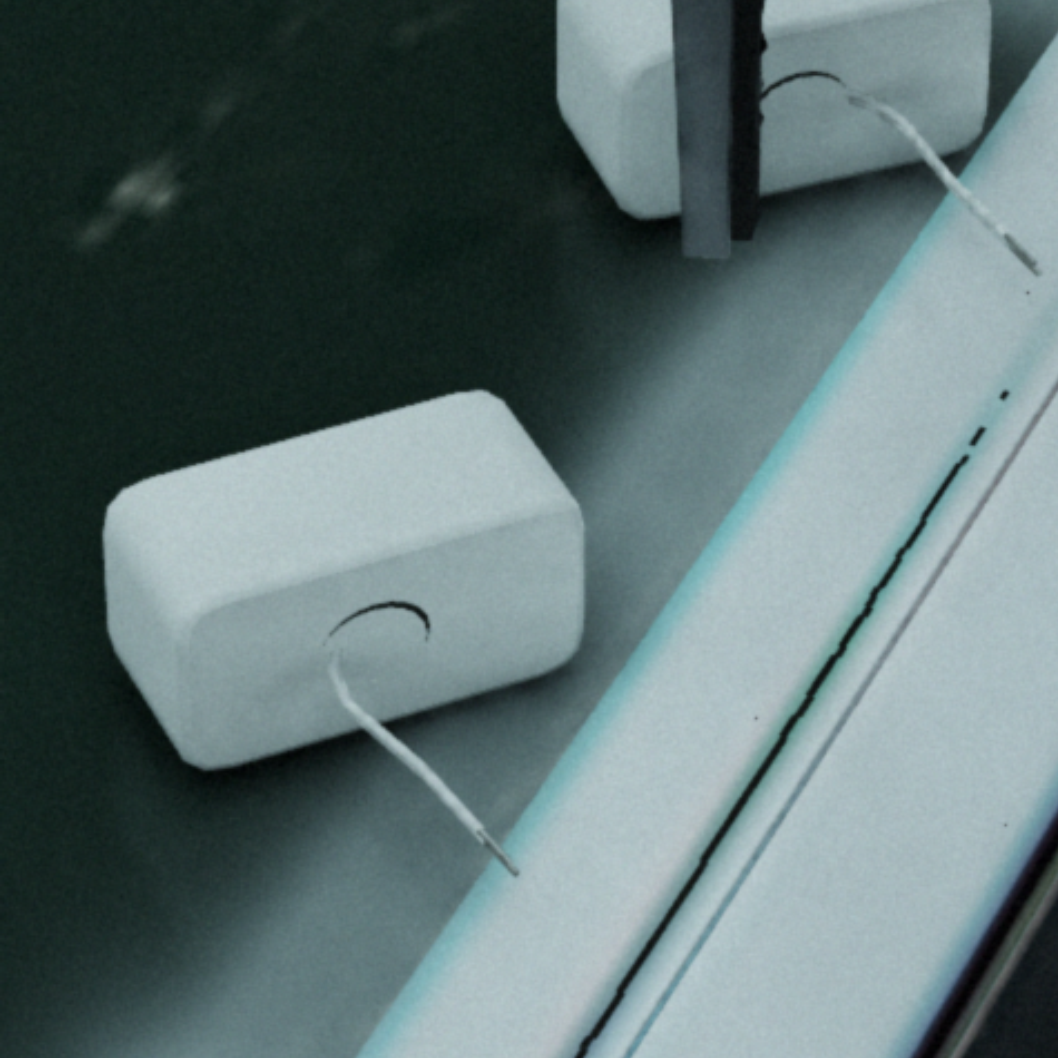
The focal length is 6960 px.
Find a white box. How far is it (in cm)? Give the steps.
Pixel: (459, 522)
Endpoints: (105, 528), (574, 653)
Size in the image = √((574 − 105)² + (653 − 528)²) = 485 px
Actual size ≈ 4.4 cm
Depth = focal length × actual size ÷ size in the image = 6960 × 4.4 ÷ 485 = 63.1 cm
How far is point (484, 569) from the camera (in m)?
0.608
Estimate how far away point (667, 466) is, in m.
0.645
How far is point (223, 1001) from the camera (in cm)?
58.7
